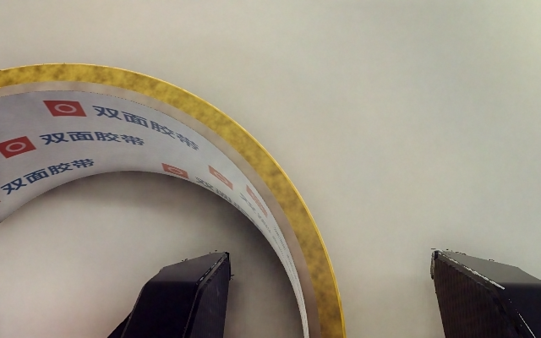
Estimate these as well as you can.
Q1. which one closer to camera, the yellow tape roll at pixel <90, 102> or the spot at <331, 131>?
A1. The closer one is the yellow tape roll at pixel <90, 102>.

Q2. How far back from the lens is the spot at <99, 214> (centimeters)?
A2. 12.2 centimeters from the camera.

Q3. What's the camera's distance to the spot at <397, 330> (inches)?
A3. The camera is 4.4 inches from the spot at <397, 330>.

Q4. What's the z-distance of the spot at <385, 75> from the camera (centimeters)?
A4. Around 12.9 centimeters.

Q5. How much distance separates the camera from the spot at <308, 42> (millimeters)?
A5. That's 133 millimeters.

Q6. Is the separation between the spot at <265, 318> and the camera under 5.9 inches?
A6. Yes

